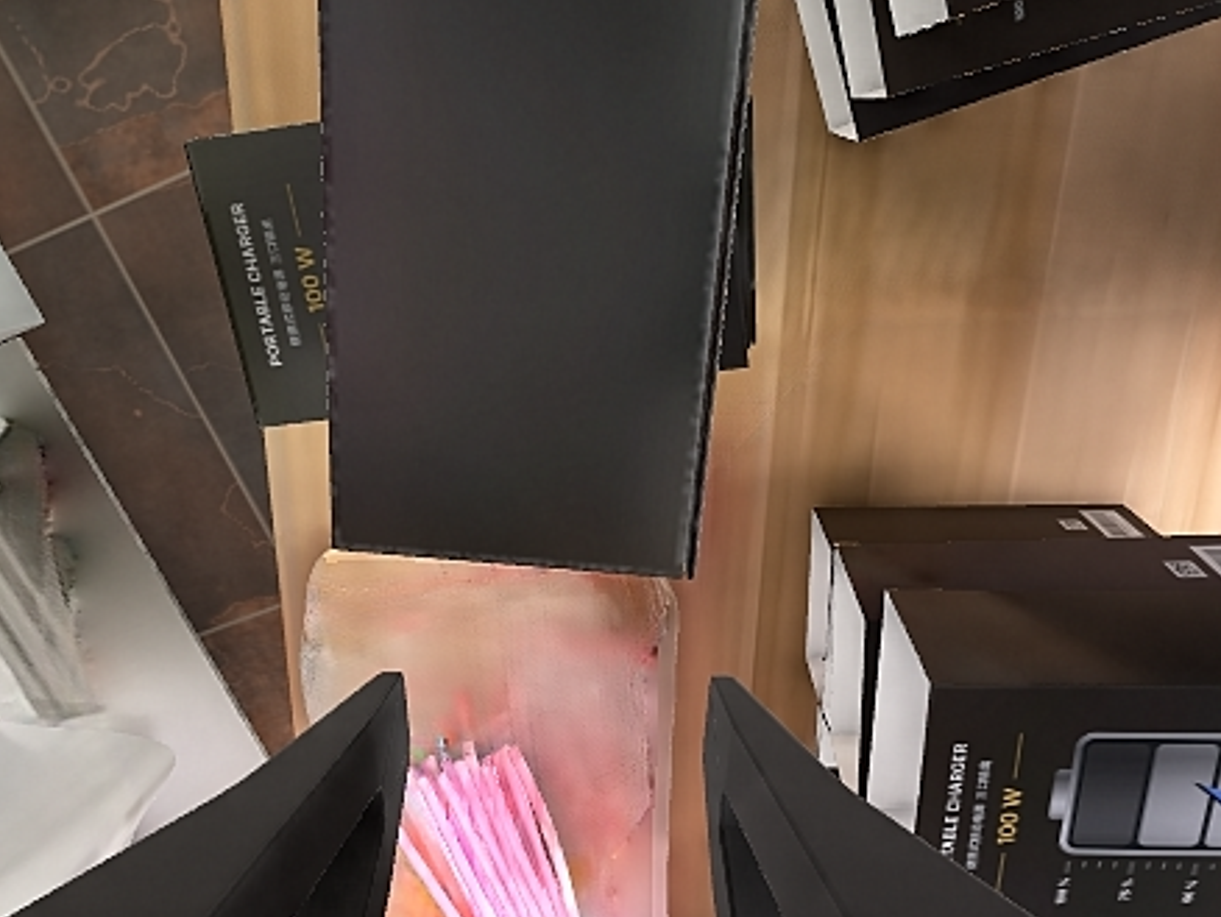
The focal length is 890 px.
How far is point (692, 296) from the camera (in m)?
0.133
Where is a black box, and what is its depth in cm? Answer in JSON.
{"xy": [472, 65], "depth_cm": 12.4}
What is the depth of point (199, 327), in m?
1.231
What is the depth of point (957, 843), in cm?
30.3
